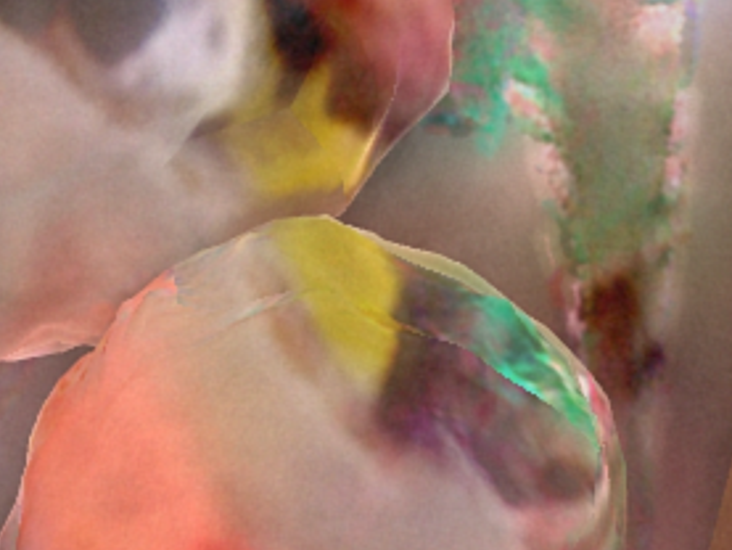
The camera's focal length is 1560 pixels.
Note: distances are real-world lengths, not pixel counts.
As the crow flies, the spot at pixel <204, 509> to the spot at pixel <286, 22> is 15 centimeters.
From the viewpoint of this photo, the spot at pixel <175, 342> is 39 centimeters away.
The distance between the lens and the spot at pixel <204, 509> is 38 centimeters.
